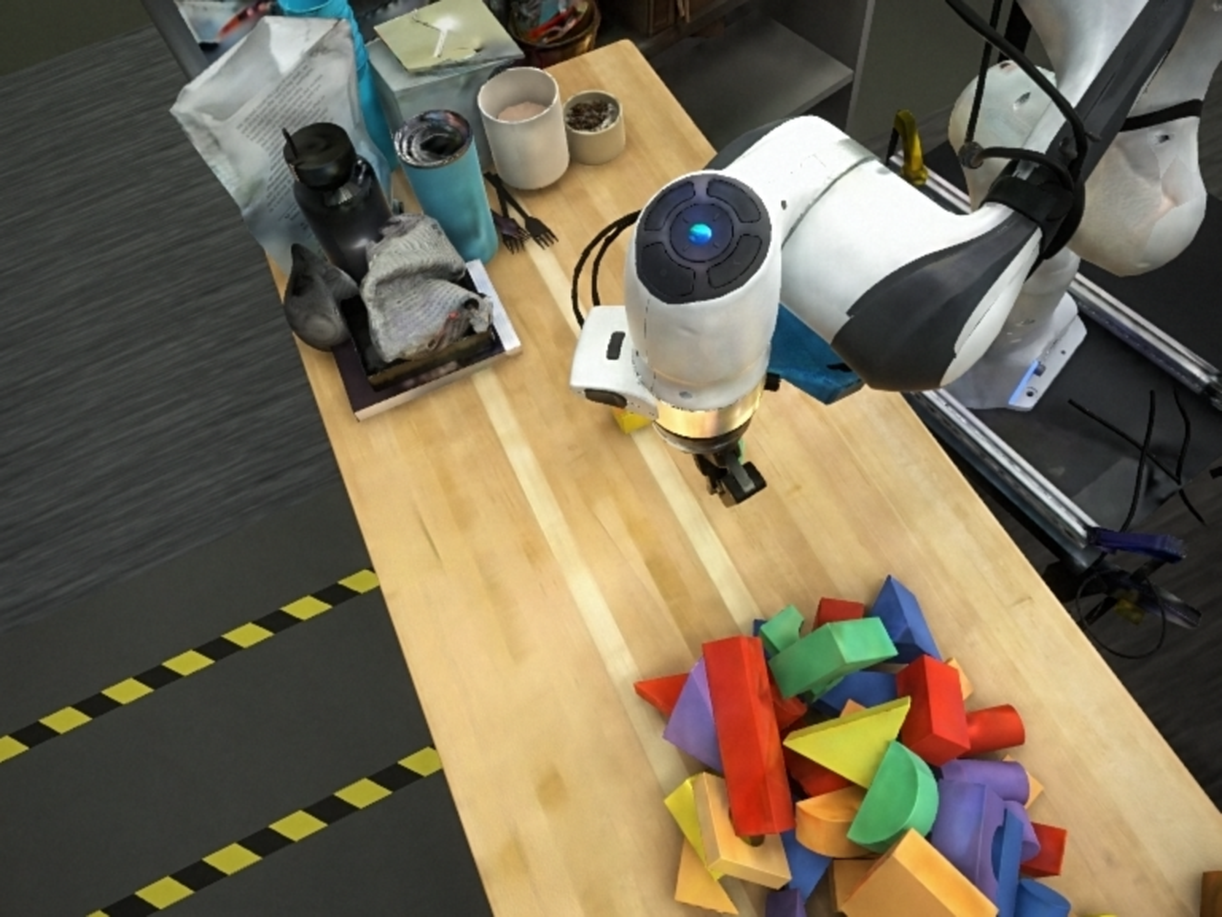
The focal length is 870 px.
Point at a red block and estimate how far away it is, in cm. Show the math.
Pixel: (729, 683)
Edges: (729, 638), (766, 833)
Span in the image = sqrt((766 - 729)^2 + (833 - 638)^2) = 198 px
Real span: about 14.9 cm
Distance from the camera = focal length * real span / span in the image = 870 * 14.9 / 198 = 65.5 cm
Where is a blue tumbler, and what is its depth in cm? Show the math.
Pixel: (420, 139)
Edges: (416, 197), (483, 181)
Span in the image = sqrt((483 - 416)^2 + (197 - 181)^2) = 69 px
Real span: about 7.8 cm
Distance from the camera = focal length * real span / span in the image = 870 * 7.8 / 69 = 98.3 cm
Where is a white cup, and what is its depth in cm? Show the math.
Pixel: (530, 148)
Edges: (486, 136), (562, 120)
Span in the image = sqrt((562 - 486)^2 + (136 - 120)^2) = 78 px
Real span: about 9.7 cm
Distance from the camera = focal length * real span / span in the image = 870 * 9.7 / 78 = 108.2 cm
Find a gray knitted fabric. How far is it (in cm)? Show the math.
Pixel: (408, 274)
Edges: (386, 221), (444, 348)
Span in the image = sqrt((444 - 386)^2 + (348 - 221)^2) = 140 px
Real span: about 16.0 cm
Distance from the camera = focal length * real span / span in the image = 870 * 16.0 / 140 = 99.4 cm
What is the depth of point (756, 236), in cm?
42.9
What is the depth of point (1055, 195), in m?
0.443
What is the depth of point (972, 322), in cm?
44.7
